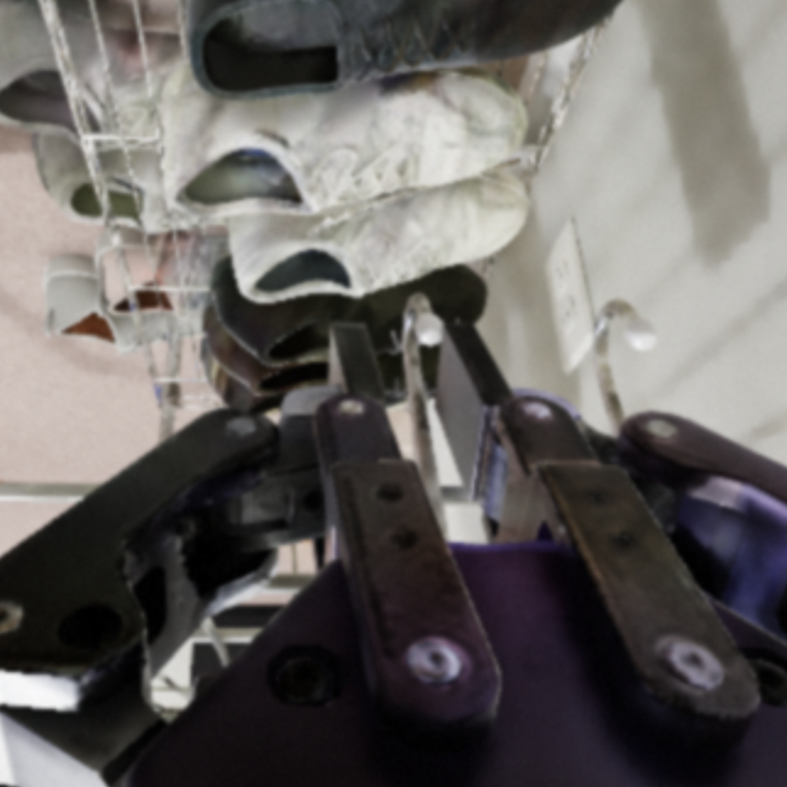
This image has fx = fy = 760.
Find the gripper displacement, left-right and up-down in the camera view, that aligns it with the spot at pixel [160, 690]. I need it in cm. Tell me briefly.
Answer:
Roughly 10.0 cm to the left and 29.2 cm down.
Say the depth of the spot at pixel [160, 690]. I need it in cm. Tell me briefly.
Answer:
Approximately 44.8 cm.
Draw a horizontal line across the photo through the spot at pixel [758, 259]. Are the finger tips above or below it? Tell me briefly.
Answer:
In the photo, the finger tips are below the spot at pixel [758, 259].
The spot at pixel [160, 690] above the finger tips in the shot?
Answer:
No.
